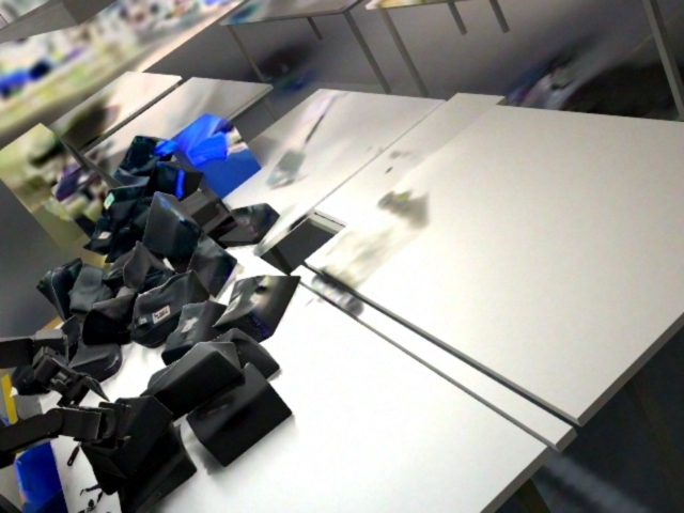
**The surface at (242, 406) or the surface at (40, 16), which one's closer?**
surface at (40, 16)

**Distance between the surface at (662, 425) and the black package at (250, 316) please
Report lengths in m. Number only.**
1.20

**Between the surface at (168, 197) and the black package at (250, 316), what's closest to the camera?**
black package at (250, 316)

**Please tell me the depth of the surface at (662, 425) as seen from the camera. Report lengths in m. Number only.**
1.68

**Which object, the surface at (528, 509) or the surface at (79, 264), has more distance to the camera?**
surface at (79, 264)

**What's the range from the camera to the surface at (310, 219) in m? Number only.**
2.94

